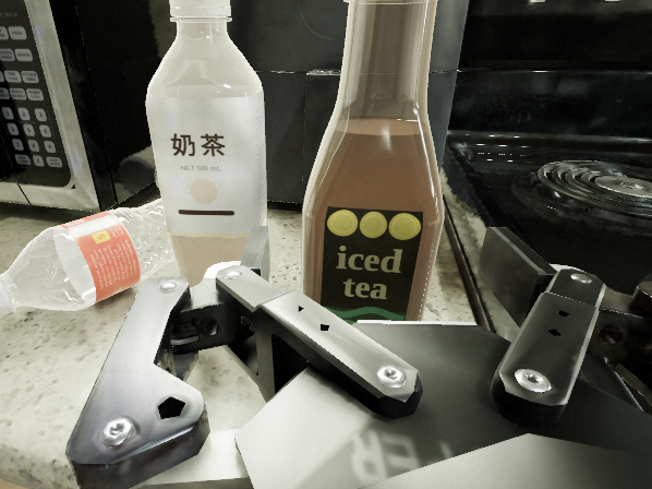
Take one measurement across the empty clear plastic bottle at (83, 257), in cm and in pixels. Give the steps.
True size ≈ 6.3 cm
Edge pixels: (73, 220), (97, 302)
Apparent size = sqrt((97 - 73)^2 + (302 - 220)^2) = 85 px
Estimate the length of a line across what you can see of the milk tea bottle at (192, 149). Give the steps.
True size ≈ 6.2 cm
Edge pixels: (153, 156), (264, 137)
Apparent size = sqrt((264 - 153)^2 + (156 - 137)^2) = 113 px
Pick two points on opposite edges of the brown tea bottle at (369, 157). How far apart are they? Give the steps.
True size ≈ 5.1 cm
Edge pixels: (316, 157), (435, 157)
Apparent size = 435 - 316 = 119 px
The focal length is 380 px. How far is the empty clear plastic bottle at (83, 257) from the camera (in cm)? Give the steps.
Depth = focal length * true size / apparent size = 380 * 6.3 / 85 = 28.2 cm
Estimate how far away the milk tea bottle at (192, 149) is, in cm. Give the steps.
Depth = focal length * true size / apparent size = 380 * 6.2 / 113 = 20.8 cm
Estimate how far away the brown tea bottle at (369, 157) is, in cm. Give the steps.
Depth = focal length * true size / apparent size = 380 * 5.1 / 119 = 16.3 cm
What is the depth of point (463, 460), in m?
0.04
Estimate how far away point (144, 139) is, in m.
0.46
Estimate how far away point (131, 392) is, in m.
0.07
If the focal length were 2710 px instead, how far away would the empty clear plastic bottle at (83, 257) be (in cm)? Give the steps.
Depth = focal length * true size / apparent size = 2710 * 6.3 / 85 = 200.9 cm
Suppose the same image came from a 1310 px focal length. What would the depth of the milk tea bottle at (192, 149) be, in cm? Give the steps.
Depth = focal length * true size / apparent size = 1310 * 6.2 / 113 = 71.9 cm
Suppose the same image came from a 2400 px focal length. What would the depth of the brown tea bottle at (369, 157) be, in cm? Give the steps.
Depth = focal length * true size / apparent size = 2400 * 5.1 / 119 = 102.9 cm
